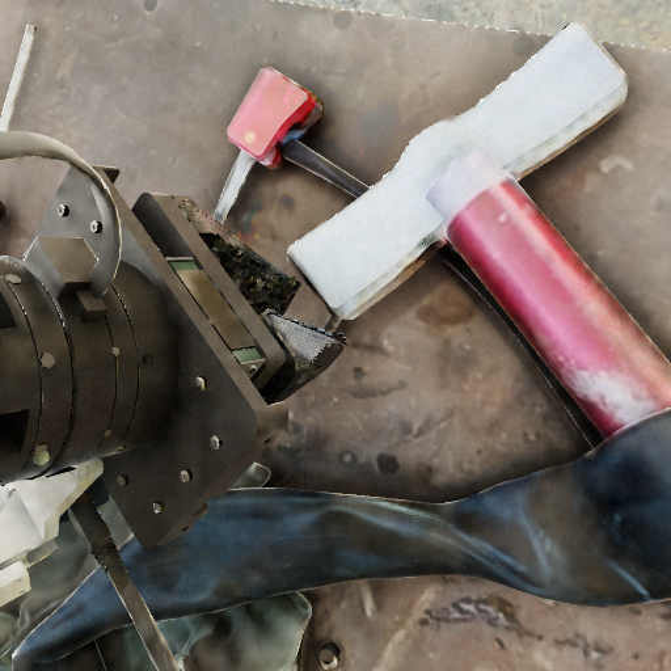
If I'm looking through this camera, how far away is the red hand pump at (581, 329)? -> 242 millimeters.
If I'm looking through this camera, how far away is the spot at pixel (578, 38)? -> 269 millimeters.
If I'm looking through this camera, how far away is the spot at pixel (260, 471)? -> 307 millimeters.
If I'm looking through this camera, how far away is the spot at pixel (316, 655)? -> 303 millimeters.
